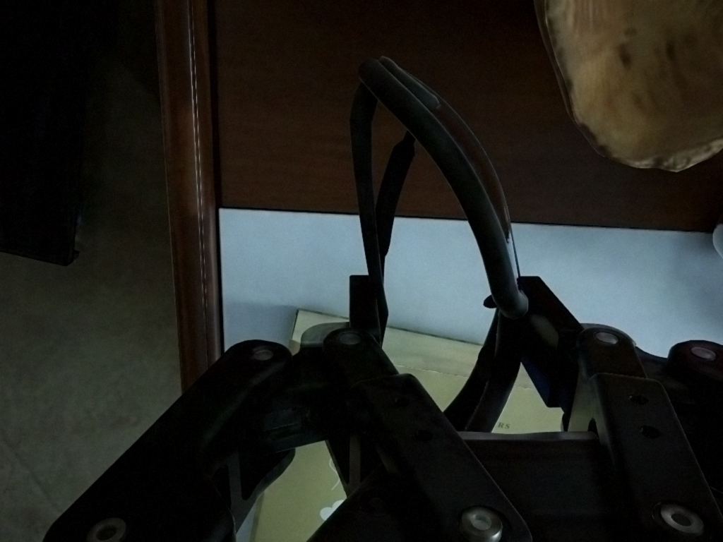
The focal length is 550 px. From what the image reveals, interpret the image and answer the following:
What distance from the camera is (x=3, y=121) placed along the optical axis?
0.487m

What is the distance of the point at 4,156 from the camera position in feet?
1.650

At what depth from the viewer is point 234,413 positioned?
0.097m

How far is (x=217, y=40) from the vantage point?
21.1cm

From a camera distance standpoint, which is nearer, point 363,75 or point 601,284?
point 363,75

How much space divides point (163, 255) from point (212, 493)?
2.056 ft

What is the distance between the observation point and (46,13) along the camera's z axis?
0.458 metres

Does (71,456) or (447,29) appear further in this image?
(71,456)

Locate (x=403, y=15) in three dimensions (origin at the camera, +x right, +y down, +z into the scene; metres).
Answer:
(0.016, -0.096, 0.208)

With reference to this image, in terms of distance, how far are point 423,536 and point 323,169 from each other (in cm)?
17.5

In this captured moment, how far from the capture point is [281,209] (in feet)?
0.778

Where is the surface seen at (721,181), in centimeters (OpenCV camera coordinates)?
(15.0, -3.7, 23.0)

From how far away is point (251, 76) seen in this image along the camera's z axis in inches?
8.48

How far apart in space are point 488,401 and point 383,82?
0.084m

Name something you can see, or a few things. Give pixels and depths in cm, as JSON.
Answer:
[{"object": "black sunglasses", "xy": [498, 262], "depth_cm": 12.7}]

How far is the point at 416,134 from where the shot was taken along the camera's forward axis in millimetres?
123

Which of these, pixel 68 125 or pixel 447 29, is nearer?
pixel 447 29

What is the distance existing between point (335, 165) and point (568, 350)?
0.426 feet
